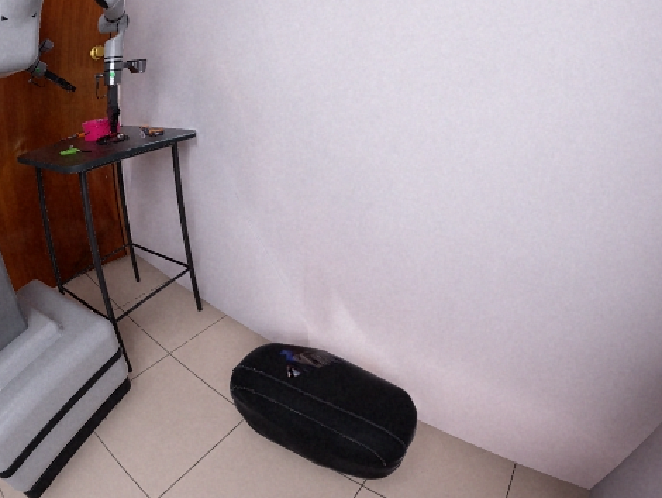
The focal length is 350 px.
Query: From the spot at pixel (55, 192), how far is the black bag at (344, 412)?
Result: ~59.8 inches
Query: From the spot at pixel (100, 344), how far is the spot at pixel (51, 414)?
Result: ~9.5 inches
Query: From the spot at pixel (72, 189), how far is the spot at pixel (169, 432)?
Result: ~46.4 inches
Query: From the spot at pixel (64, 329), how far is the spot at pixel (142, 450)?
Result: ~15.9 inches
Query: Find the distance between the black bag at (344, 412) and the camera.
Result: ~30.1 inches
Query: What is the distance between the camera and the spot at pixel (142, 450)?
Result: ~30.7 inches
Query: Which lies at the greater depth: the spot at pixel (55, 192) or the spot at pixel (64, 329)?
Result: the spot at pixel (55, 192)
